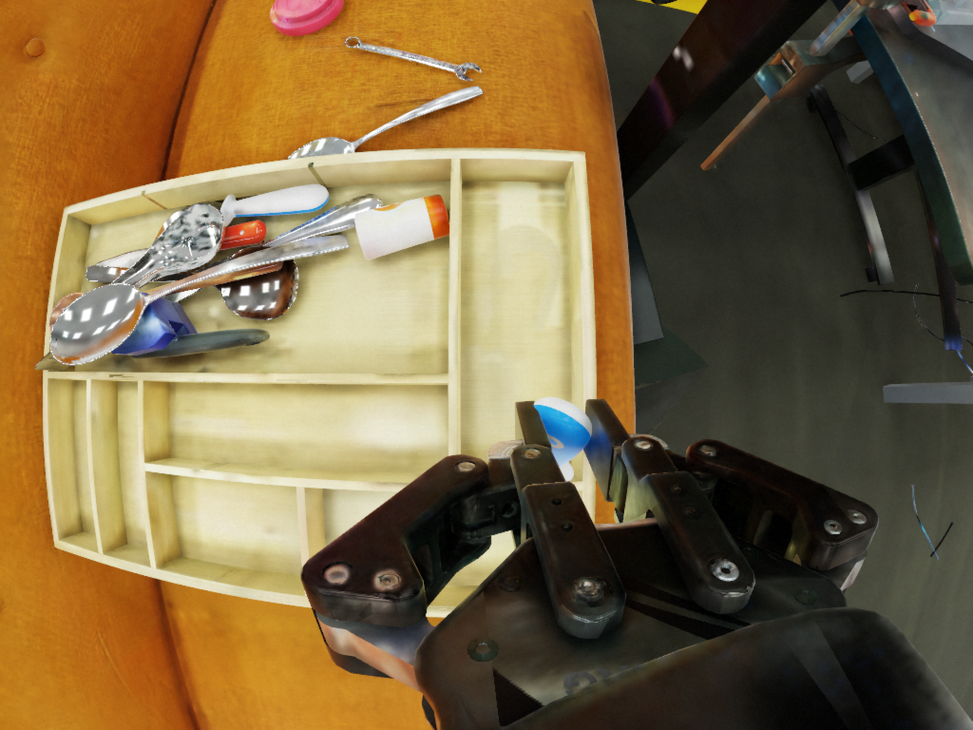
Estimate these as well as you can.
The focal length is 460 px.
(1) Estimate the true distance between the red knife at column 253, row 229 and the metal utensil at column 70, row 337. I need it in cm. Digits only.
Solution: 16.1
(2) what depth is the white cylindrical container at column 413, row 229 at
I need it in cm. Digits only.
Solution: 28.2
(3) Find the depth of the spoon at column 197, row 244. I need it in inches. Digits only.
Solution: 11.4
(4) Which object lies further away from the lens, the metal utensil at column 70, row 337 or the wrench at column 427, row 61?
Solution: wrench
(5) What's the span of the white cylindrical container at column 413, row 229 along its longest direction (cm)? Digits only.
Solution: 5.9
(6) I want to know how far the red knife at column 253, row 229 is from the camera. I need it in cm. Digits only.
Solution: 29.3
